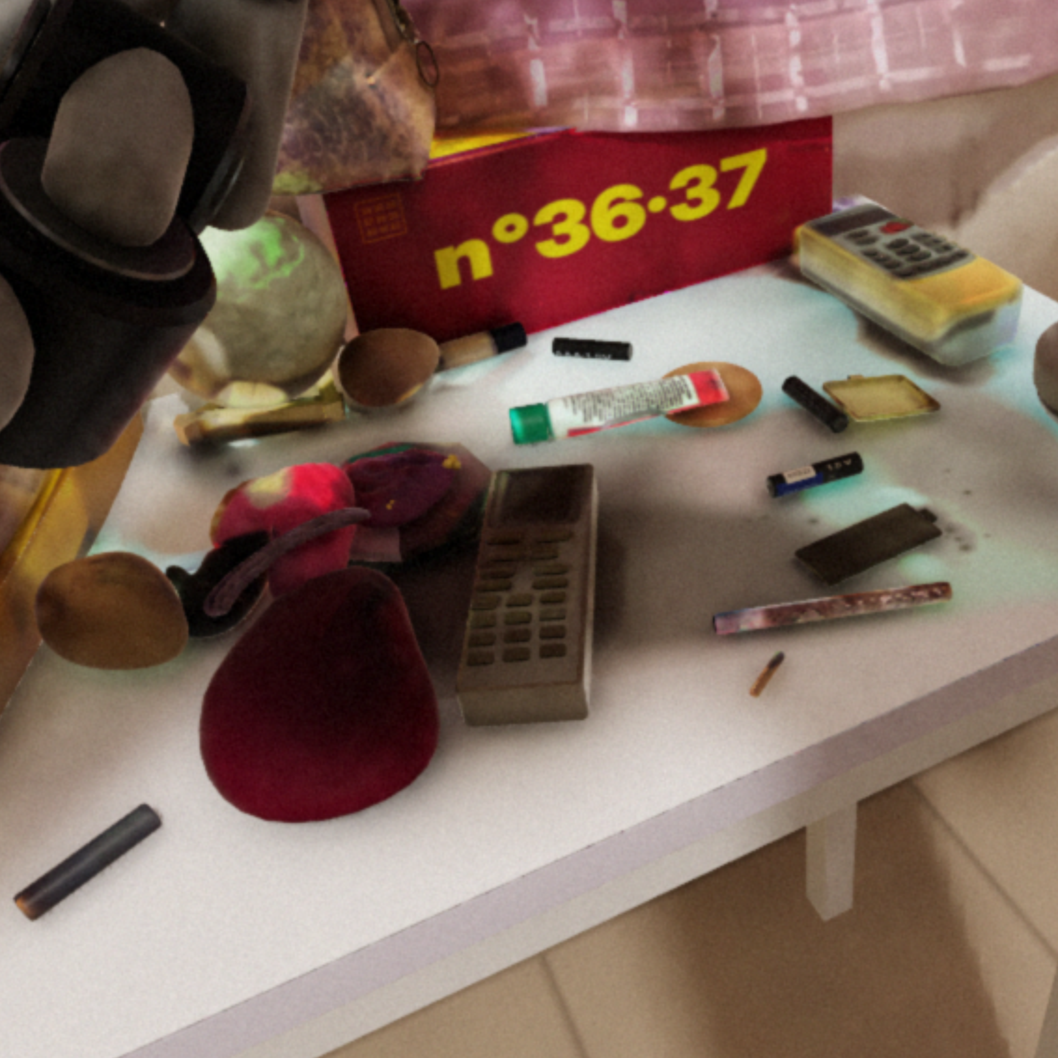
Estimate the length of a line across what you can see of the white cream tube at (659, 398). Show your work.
True size ≈ 8.8 cm
Edge pixels: (547, 421), (723, 385)
Size in the image = sqrt((723 - 547)^2 + (421 - 385)^2) = 180 px
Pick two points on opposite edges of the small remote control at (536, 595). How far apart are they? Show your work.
True size ≈ 4.7 cm
Edge pixels: (472, 592), (593, 598)
Size in the image = sqrt((593 - 472)^2 + (598 - 592)^2) = 121 px
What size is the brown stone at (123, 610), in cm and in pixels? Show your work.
True size ≈ 5.2 cm
Edge pixels: (40, 634), (177, 595)
Size in the image = sqrt((177 - 40)^2 + (634 - 595)^2) = 142 px
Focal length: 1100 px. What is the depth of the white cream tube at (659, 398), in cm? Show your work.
Depth = focal length * true size / size in the image = 1100 * 8.8 / 180 = 53.8 cm
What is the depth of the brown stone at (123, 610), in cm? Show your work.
Depth = focal length * true size / size in the image = 1100 * 5.2 / 142 = 40.3 cm
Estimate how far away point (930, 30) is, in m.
0.622
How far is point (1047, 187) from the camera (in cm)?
88.6
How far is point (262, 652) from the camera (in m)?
0.395
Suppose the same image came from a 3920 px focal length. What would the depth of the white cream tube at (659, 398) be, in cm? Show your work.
Depth = focal length * true size / size in the image = 3920 * 8.8 / 180 = 191.6 cm
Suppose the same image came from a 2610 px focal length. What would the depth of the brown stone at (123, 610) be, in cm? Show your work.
Depth = focal length * true size / size in the image = 2610 * 5.2 / 142 = 95.6 cm
